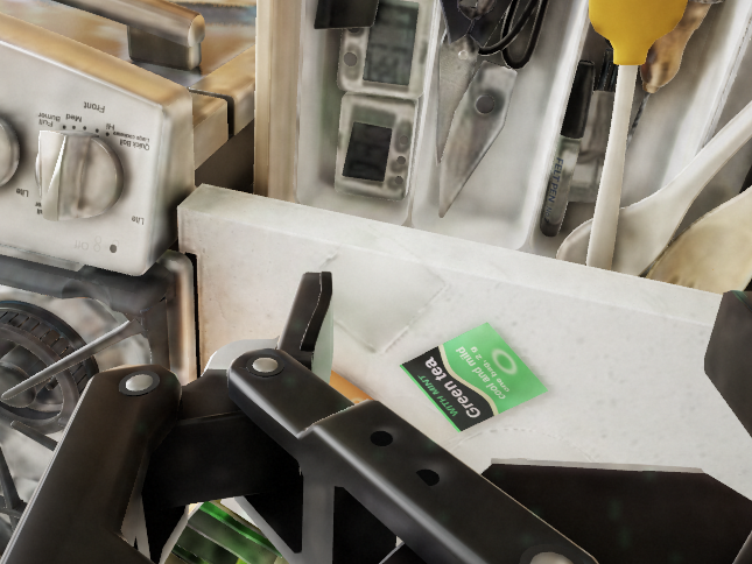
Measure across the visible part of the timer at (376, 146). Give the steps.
Real size ~ 5.9 cm
Edges: (338, 142), (412, 150)
Size in pixels = sqrt((412 - 338)**2 + (150 - 142)**2) = 74 px
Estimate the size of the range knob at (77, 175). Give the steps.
Real size ~ 5.4 cm
Edges: (35, 175), (123, 175)
Size in pixels = 123 - 35 = 88 px
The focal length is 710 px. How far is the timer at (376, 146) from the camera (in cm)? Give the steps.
Depth = focal length * real size / size in pixels = 710 * 5.9 / 74 = 56.6 cm
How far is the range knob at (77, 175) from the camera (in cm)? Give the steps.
Depth = focal length * real size / size in pixels = 710 * 5.4 / 88 = 43.6 cm
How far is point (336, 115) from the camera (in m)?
0.566
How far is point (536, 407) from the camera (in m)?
0.470
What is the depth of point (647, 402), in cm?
44.8
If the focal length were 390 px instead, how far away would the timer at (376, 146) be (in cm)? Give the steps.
Depth = focal length * real size / size in pixels = 390 * 5.9 / 74 = 31.1 cm
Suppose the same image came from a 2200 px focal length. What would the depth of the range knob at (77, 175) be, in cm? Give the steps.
Depth = focal length * real size / size in pixels = 2200 * 5.4 / 88 = 135.0 cm
